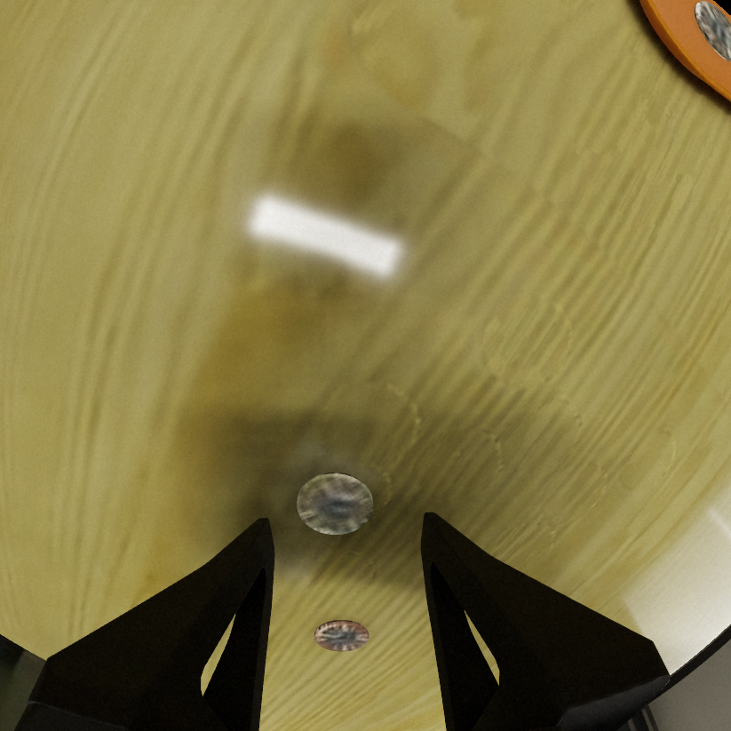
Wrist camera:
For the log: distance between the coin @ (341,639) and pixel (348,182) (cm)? 17.6 centimeters
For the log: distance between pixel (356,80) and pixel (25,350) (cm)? 13.0 centimeters
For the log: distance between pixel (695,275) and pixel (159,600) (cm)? 17.5 centimeters
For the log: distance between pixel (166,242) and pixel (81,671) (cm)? 10.0 centimeters
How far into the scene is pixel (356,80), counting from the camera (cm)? 8.7 centimeters
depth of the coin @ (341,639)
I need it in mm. 149 millimeters
